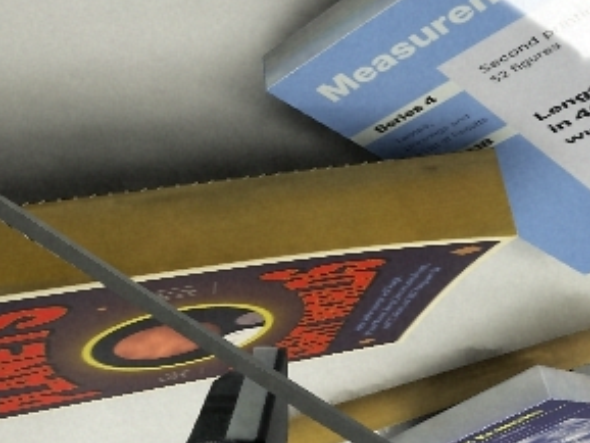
Seen from the camera, the dark blue book at (537, 435) lies at a depth of 47 cm.
The spot at pixel (523, 346) is at a depth of 46 cm.
When the spot at pixel (533, 384) and the spot at pixel (109, 395) are compared by distance to the camera, the closer is the spot at pixel (109, 395).
The range from the camera to the spot at pixel (386, 121) is 23 cm.
Relative to the camera, the spot at pixel (158, 176) sits at a depth of 25 cm.
The depth at the spot at pixel (43, 25) is 19 cm.
